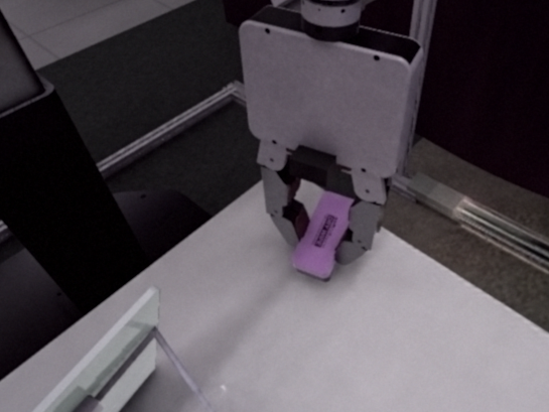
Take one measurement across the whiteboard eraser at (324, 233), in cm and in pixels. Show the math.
Real size ~ 11.0 cm
Opposite edges: (308, 275), (340, 195)
Size in pixels = sqrt((340 - 308)**2 + (275 - 195)**2) = 86 px
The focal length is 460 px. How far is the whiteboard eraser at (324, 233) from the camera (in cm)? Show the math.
Distance = focal length * real size / size in pixels = 460 * 11.0 / 86 = 58.8 cm
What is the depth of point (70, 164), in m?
0.659
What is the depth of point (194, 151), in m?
1.636
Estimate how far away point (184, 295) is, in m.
0.563
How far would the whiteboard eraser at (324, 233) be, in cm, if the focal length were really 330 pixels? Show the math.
Distance = focal length * real size / size in pixels = 330 * 11.0 / 86 = 42.2 cm
